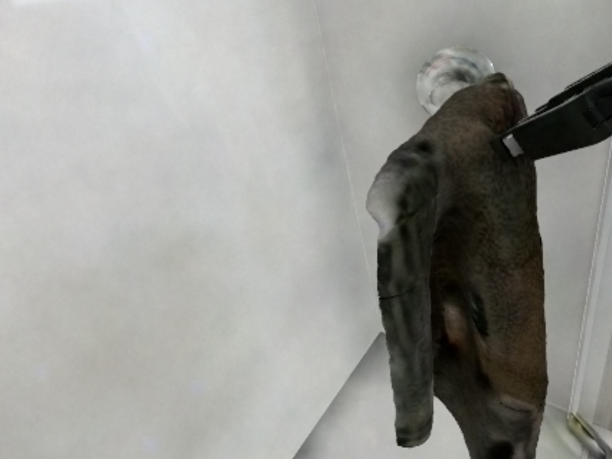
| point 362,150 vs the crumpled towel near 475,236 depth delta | 75 centimetres |
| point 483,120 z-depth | 29 centimetres |
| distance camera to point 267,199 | 89 centimetres |
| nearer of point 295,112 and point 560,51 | point 560,51 |
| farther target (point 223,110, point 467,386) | point 223,110 |
